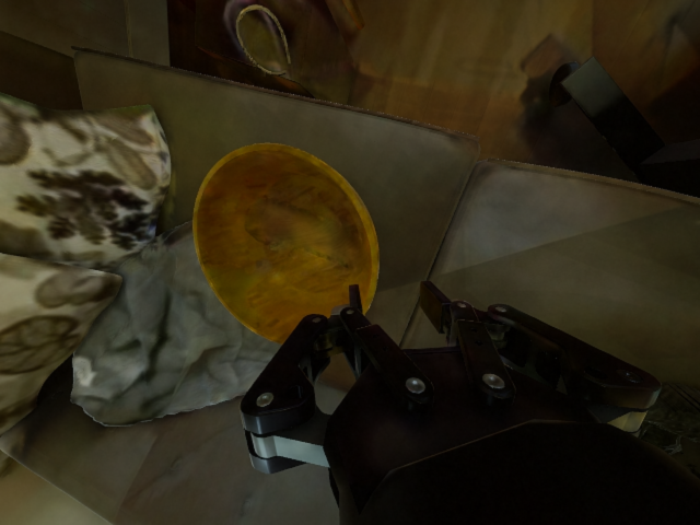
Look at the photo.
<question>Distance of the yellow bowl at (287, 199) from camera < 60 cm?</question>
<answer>yes</answer>
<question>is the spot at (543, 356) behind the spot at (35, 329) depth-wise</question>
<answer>no</answer>
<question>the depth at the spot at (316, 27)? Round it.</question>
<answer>around 46 cm</answer>
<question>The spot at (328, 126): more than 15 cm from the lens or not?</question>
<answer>yes</answer>
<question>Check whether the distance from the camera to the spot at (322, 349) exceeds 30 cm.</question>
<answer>no</answer>
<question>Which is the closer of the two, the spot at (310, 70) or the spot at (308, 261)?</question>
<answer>the spot at (308, 261)</answer>
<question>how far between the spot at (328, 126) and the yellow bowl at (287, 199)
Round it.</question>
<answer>around 14 cm</answer>
